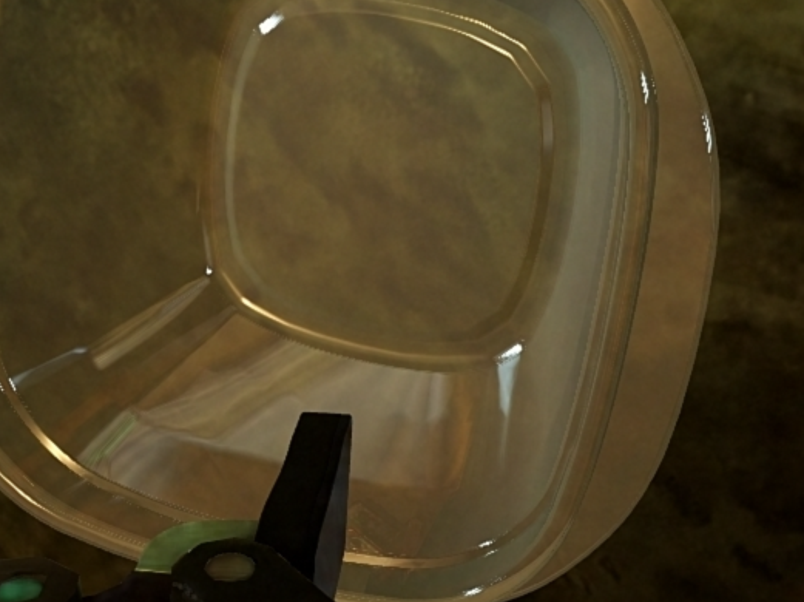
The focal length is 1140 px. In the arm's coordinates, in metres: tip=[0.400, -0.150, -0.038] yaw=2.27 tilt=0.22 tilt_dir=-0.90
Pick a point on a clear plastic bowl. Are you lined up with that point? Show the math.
Clear plastic bowl: at (377, 64)
Where the gripper would land: (669, 344)
Gap right in the picture ≈ -0.085 m
Gap up in the picture ≈ 0.035 m
Picture right, in the arm's axes = (cos(yaw), sin(yaw)) = (cos(2.27), sin(2.27)) = (-0.644, 0.765)
Picture up, in the arm's axes = (-sin(yaw), cos(yaw)) = (-0.765, -0.644)
Move = gap right · picture right + gap up · picture up = -0.085 · (-0.644, 0.765) + 0.035 · (-0.765, -0.644) = (0.028, -0.088) m
New position = tip + move = (0.400, -0.150) + (0.028, -0.088) = (0.428, -0.238) m
Length of the move = √(0.028² + (-0.088)²) = 0.092 m
Lined up (within 0.02 m)? 0.092 ≥ 0.02, so no
